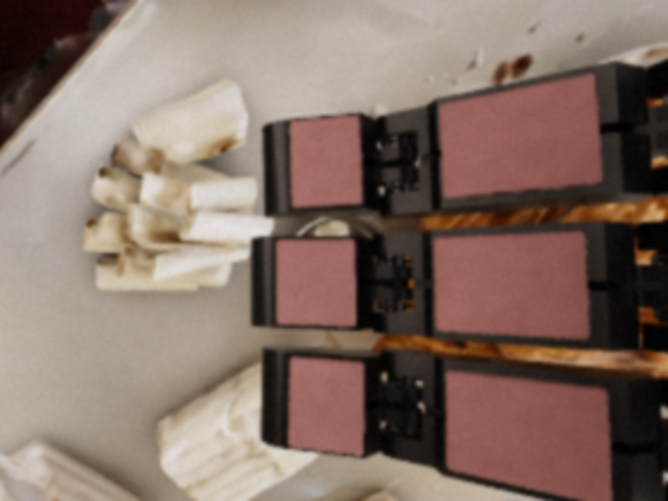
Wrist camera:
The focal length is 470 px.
the point at (385, 402) distance from lens	5.6 in
line length the point at (187, 459) to the point at (355, 194)	12.9 in
the point at (187, 459) depth value	14.6 in
distance camera to the point at (324, 230)	13.1 in
camera range to the point at (355, 194)	5.2 in
depth reading for the point at (10, 128)	35.4 in
